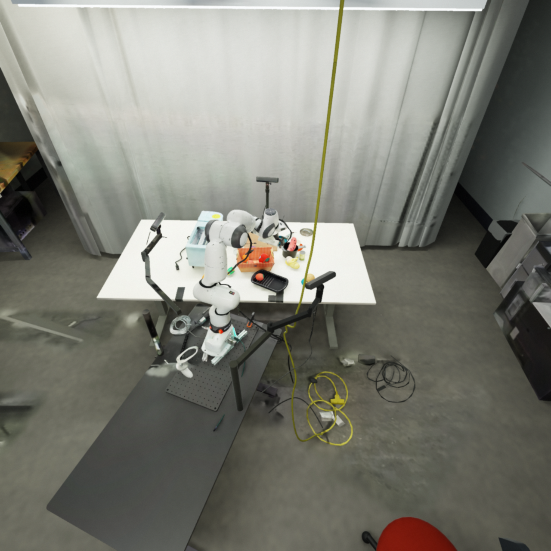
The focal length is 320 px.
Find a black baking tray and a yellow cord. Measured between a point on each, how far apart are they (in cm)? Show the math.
Black baking tray: at (273, 280), depth ≈ 220.6 cm
Yellow cord: at (329, 114), depth ≈ 97.6 cm
Difference in the image plane ≈ 56.4 cm
Depth difference = 220.6 − 97.6 = 123.0 cm
Total distance = √(difference in the image plane² + depth difference²) = √(56.4² + 123.0²) = 135.3 cm
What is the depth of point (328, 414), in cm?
228.5
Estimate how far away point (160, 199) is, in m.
3.02
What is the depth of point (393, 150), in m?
2.88
